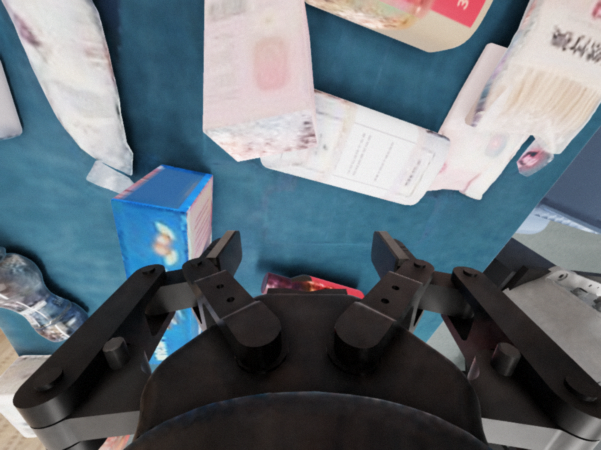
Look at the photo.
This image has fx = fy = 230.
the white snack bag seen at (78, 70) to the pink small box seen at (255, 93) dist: 13.8 centimetres
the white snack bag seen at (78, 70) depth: 16.6 centimetres
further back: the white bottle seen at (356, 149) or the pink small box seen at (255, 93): the white bottle
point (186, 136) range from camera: 23.0 centimetres
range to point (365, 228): 30.8 centimetres
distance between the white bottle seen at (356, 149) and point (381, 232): 10.8 centimetres
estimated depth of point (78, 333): 6.9 centimetres
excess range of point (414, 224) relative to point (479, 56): 9.4 centimetres
